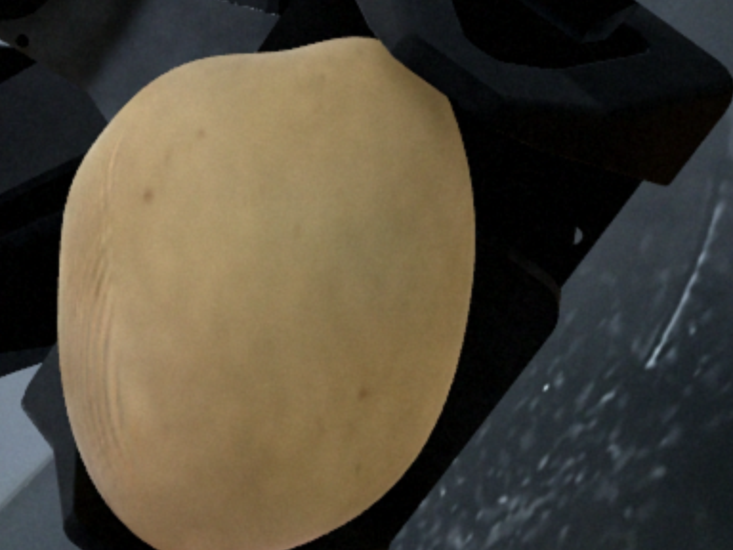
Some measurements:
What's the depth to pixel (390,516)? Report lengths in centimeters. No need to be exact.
25 cm
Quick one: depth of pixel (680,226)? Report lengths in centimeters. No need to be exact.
56 cm
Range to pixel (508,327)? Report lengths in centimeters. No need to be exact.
25 cm
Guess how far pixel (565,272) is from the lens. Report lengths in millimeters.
265 mm
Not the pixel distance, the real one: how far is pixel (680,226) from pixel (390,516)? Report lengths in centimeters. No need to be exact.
33 cm
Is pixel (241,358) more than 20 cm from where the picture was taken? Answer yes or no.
No
